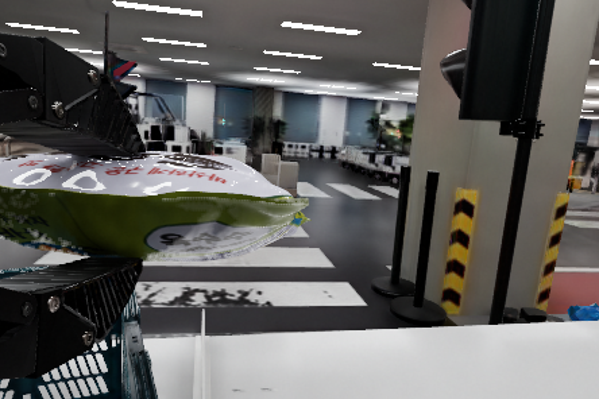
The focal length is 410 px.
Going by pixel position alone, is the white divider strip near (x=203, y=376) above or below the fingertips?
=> The white divider strip near (x=203, y=376) appears below the fingertips in the image.
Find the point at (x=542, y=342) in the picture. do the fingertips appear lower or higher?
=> In the picture, the fingertips appear higher than the point at (x=542, y=342).
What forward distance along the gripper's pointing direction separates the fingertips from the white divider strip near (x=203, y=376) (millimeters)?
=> Still 269 mm.
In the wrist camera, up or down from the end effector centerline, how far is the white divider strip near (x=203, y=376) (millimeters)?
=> 182 mm down.
